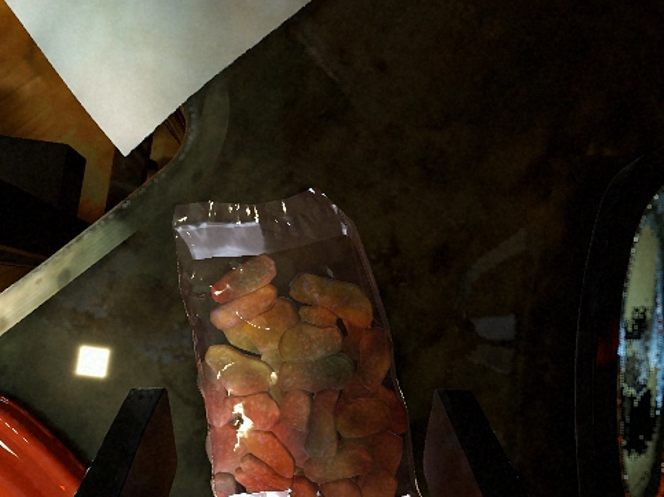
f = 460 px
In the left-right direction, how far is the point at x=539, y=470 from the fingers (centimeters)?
10.1 centimeters right
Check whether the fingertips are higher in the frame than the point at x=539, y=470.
yes
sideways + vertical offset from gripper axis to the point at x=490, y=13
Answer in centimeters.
8.6 centimeters right and 8.4 centimeters up
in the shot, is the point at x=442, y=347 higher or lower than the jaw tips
higher
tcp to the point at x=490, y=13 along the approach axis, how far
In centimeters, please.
16.7 centimeters
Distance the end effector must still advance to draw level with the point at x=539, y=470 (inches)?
2.6 inches
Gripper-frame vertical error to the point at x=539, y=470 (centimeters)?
8.8 centimeters down
